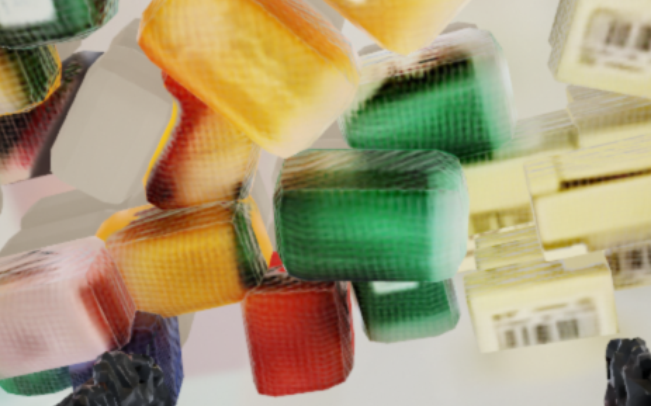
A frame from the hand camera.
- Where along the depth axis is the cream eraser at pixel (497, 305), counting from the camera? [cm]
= 18.8
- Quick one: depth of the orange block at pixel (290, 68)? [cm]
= 14.7
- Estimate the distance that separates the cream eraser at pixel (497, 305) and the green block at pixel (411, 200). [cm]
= 4.4
